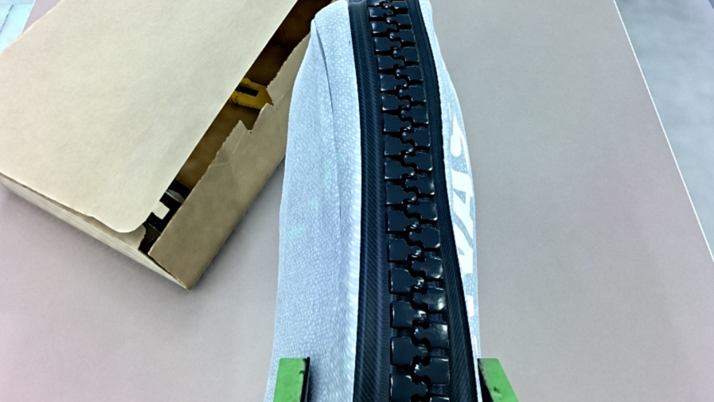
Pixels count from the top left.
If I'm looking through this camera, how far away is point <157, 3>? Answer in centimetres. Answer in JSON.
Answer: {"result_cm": 32.2}
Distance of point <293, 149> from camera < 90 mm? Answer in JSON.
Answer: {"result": false}
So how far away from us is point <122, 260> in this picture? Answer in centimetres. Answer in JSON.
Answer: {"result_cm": 33.5}
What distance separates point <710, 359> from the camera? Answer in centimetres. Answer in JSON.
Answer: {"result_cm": 31.1}
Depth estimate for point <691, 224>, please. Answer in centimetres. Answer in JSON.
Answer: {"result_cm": 35.6}
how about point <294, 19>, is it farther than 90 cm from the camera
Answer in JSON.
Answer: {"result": false}
